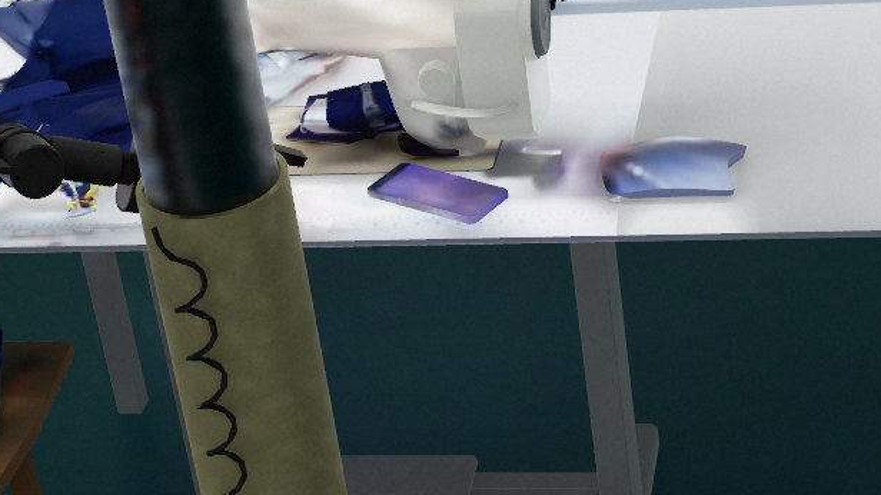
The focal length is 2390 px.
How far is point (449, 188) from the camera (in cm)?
285.4
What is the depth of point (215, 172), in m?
2.350
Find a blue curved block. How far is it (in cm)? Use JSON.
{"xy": [631, 172], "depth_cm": 281.3}
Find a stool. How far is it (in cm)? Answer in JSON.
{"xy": [3, 454], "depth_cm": 285.8}
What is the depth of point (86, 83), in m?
3.215
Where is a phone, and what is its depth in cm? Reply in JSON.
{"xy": [418, 188], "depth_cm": 286.4}
